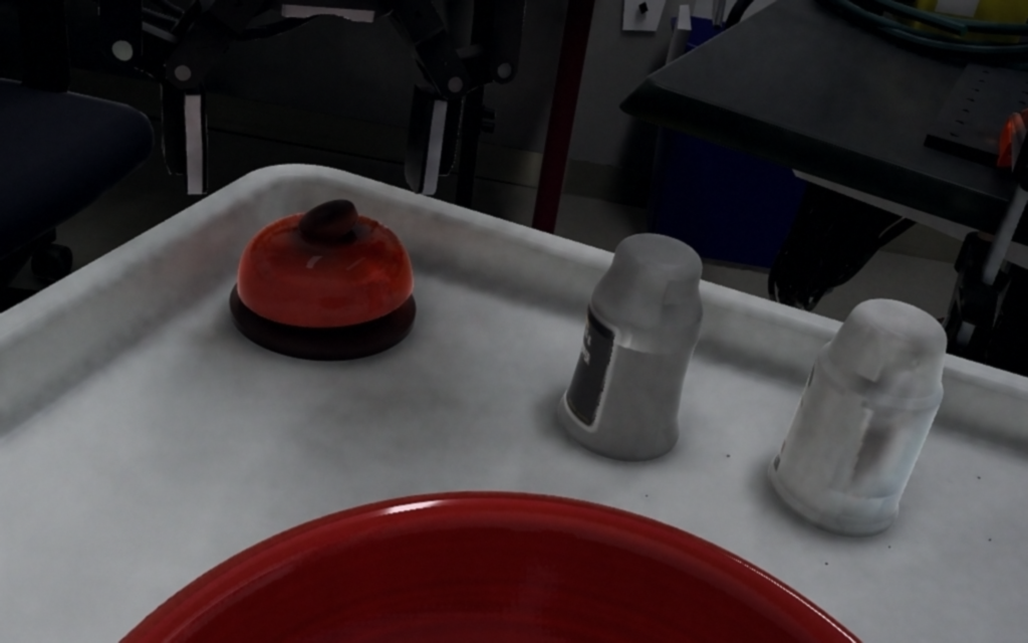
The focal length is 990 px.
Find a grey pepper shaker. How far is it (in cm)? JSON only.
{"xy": [624, 367], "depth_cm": 32.1}
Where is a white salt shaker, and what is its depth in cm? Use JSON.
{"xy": [860, 438], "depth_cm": 30.3}
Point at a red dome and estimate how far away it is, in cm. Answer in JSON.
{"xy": [319, 259], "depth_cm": 35.5}
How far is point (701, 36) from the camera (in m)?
2.121
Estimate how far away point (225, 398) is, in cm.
33.4
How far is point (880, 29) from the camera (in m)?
0.663
